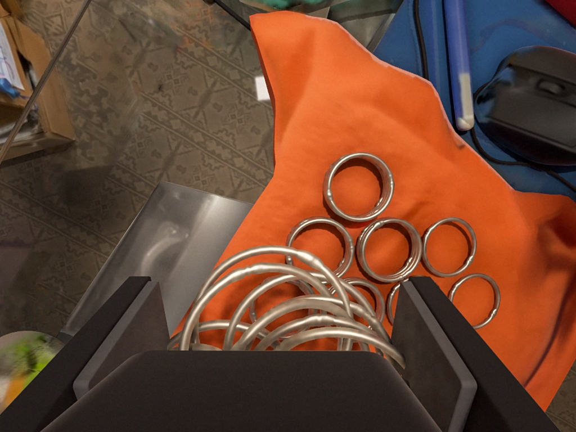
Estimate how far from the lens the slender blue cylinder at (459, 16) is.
20.0 centimeters.
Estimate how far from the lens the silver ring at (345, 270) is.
15.7 centimeters.
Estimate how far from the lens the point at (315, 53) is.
18.3 centimeters.
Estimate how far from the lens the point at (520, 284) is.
19.1 centimeters.
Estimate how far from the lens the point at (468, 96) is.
20.4 centimeters.
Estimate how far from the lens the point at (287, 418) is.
1.6 centimeters.
